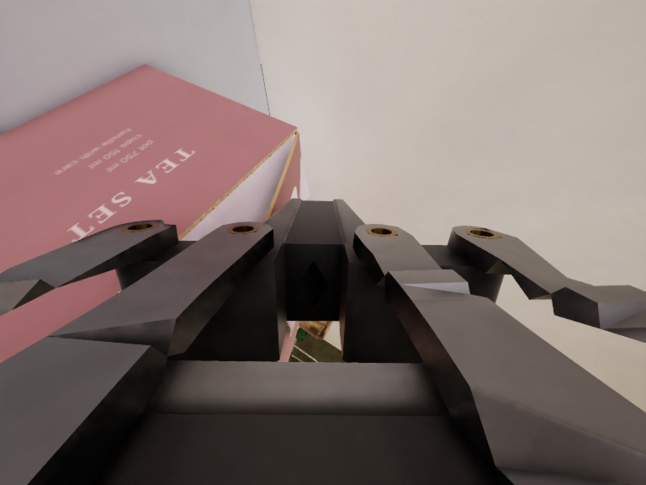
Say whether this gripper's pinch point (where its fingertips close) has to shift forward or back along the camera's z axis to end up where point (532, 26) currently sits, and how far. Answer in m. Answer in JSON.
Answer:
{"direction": "forward", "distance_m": 0.033}

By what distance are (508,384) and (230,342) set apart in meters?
0.047

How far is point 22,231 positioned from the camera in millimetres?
99

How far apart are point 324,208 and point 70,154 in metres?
0.133

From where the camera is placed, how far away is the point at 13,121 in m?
0.131

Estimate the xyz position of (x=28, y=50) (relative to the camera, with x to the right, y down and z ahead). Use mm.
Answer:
(-150, -98, 124)

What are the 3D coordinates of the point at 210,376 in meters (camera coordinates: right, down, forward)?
(-0.010, 0.012, 0.022)

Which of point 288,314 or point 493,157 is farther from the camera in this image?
point 493,157

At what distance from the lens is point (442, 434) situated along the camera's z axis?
0.018 m

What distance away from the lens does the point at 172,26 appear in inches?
6.77

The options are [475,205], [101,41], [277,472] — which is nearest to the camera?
[277,472]

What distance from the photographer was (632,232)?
0.192 meters

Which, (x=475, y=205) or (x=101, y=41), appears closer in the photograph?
(x=101, y=41)

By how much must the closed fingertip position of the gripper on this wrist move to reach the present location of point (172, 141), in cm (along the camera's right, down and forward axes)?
(-7.6, -4.5, 1.9)

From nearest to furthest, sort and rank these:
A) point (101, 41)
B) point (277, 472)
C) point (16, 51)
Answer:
point (277, 472), point (16, 51), point (101, 41)

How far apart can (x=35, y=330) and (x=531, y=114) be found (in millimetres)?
282

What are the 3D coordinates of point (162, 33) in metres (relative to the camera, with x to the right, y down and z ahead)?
(-0.111, -0.144, 0.169)

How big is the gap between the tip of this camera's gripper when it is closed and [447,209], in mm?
212

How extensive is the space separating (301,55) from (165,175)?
18.7 centimetres

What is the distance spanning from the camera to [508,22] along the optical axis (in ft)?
0.478

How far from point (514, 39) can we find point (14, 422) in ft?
0.764

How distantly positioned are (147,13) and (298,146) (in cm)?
13.7

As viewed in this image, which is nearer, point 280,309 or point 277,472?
point 277,472

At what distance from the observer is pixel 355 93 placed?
226 millimetres

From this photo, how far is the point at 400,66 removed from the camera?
0.191 metres

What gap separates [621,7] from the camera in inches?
4.82

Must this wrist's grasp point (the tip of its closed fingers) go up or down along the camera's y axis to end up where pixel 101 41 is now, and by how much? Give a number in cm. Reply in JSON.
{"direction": "up", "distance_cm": 11.2}
